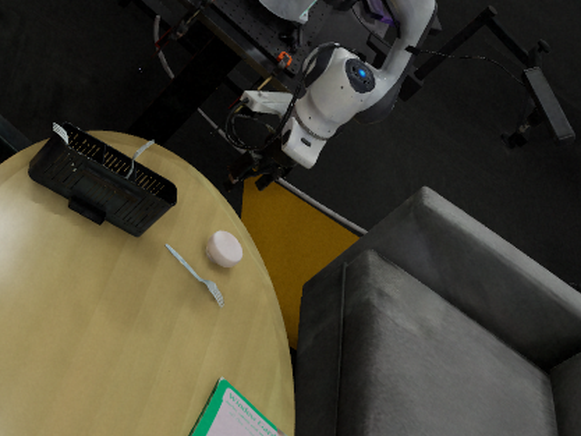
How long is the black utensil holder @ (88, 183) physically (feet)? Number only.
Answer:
0.9
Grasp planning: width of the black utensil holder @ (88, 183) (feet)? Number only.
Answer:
0.5
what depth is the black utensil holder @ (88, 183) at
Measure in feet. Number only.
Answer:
7.8
